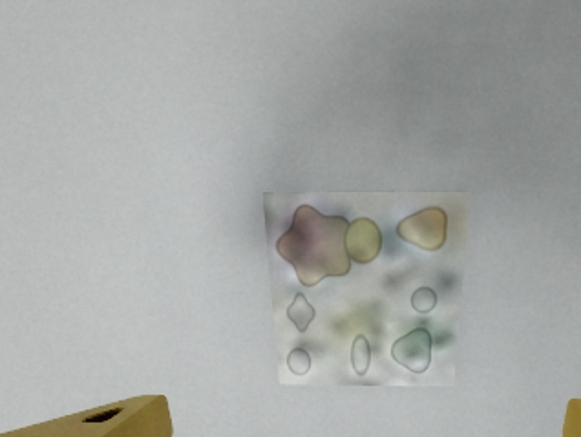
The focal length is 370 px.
In this image, the depth of the sticker sheet at column 380, row 284 is roughly 130 millimetres.
The camera is separated from the spot at pixel column 311, row 255 by 131 millimetres.
Between the spot at pixel column 101, row 88 and the spot at pixel column 369, row 406, the object deeper in the scene is the spot at pixel column 369, row 406.
Between the spot at pixel column 44, row 415 and the spot at pixel column 391, row 357, the one that comes first in depth is the spot at pixel column 391, row 357.
Comparing the spot at pixel column 99, row 128 and the spot at pixel column 274, row 372, the more distant object is the spot at pixel column 274, row 372.
